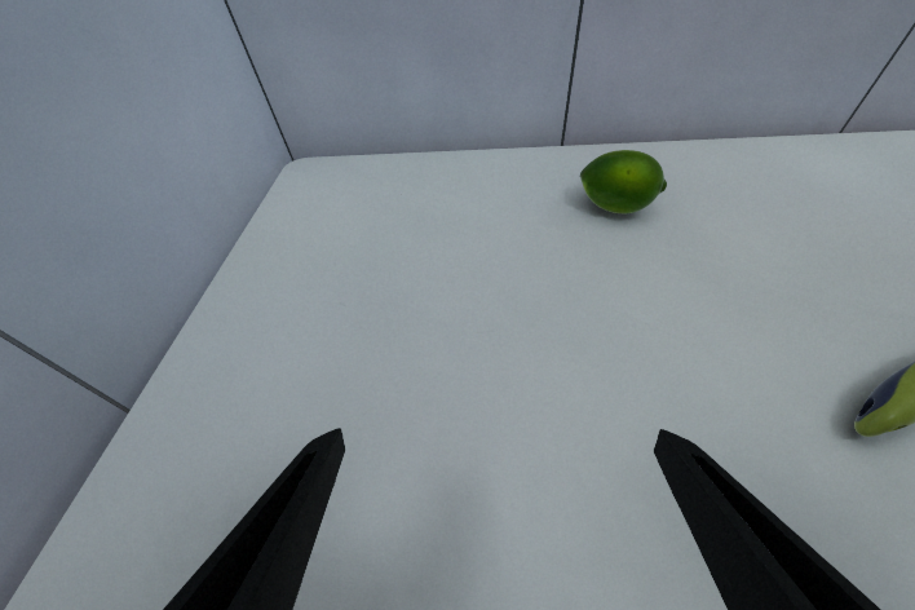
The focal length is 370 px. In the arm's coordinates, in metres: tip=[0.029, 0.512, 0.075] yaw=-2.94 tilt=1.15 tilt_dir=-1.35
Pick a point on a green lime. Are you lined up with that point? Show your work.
Green lime: at (633, 190)
Spot straight below the gripper: (496, 538)
Error right in the image: about 0.154 m
Error up in the image: about 0.302 m
Image right, in the arm's axes = (cos(yaw), sin(yaw)) = (cos(-2.94), sin(-2.94)) = (-0.980, -0.200)
Image up, in the arm's axes = (-sin(yaw), cos(yaw)) = (0.200, -0.980)
Move = error right * image right + error up * image up = 0.154 * (-0.980, -0.200) + 0.302 * (0.200, -0.980) = (-0.091, -0.327) m
Target = tip + move = (0.029, 0.512) + (-0.091, -0.327) = (-0.062, 0.185) m
Length of the move = sqrt((-0.091)^2 + (-0.327)^2) = 0.339 m
Lined up (within 0.02 m)? 0.339 >= 0.02, so no
